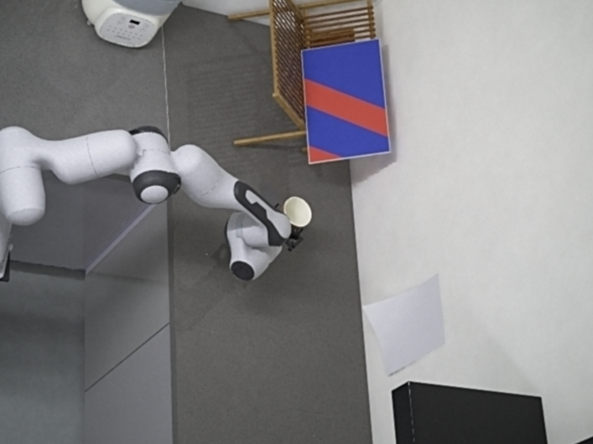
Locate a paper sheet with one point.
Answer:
(411, 328)

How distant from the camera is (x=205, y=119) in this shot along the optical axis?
14.122 feet

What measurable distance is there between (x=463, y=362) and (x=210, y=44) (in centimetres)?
131.5

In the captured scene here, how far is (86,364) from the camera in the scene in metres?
4.591

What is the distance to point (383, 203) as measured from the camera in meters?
4.289

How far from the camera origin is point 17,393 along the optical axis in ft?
15.001

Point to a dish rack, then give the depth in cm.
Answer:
(336, 33), 456.4 cm

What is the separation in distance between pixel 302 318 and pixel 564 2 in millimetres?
1196

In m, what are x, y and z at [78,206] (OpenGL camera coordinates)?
(-0.650, 0.046, -4.297)

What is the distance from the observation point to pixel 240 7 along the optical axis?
4.469 metres

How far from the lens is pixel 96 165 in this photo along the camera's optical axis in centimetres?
352.8

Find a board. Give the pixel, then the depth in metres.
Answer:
(353, 128), 4.241 metres

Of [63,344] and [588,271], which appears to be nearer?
[588,271]

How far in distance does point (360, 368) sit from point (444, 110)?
0.796 m

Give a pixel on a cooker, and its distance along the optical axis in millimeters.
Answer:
[143, 28], 4174 millimeters

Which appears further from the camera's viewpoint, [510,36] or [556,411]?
[510,36]

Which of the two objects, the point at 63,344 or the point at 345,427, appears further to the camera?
the point at 63,344

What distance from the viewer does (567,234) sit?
349.5cm

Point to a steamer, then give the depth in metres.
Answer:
[160,6], 4.095 metres

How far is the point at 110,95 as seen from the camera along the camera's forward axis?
4.170 metres

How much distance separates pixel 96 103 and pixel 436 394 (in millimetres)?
1416

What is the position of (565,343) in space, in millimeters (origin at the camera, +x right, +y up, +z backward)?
(644, -292, -3437)
